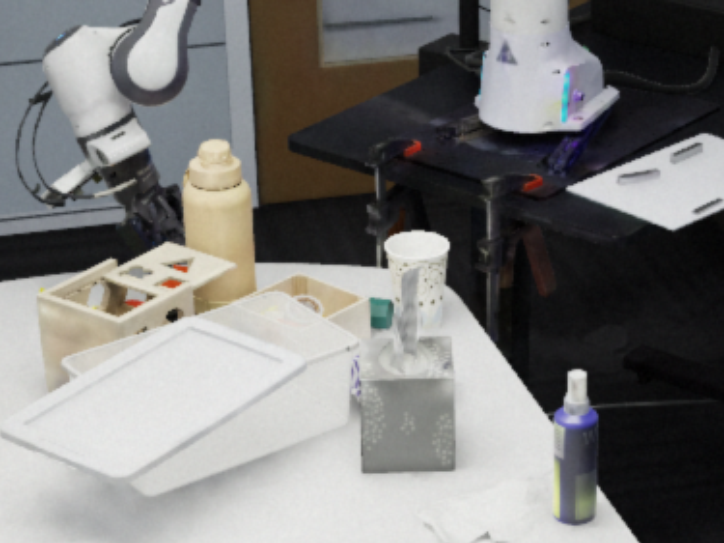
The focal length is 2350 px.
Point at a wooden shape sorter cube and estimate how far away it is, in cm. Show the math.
Position in the image: (72, 310)
Endpoints: (40, 345), (209, 255)
Size in the image = √((209 - 40)² + (345 - 255)²) = 191 px
Actual size ≈ 25.6 cm
Depth = focal length × actual size / size in the image = 2350 × 25.6 / 191 = 315.0 cm
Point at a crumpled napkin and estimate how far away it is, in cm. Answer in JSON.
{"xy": [499, 516], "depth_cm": 274.2}
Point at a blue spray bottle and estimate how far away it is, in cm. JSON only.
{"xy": [566, 484], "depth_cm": 271.8}
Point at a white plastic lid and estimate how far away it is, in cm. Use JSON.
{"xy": [192, 358], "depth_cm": 285.1}
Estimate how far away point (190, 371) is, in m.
2.822
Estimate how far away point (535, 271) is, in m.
3.326
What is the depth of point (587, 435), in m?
2.690
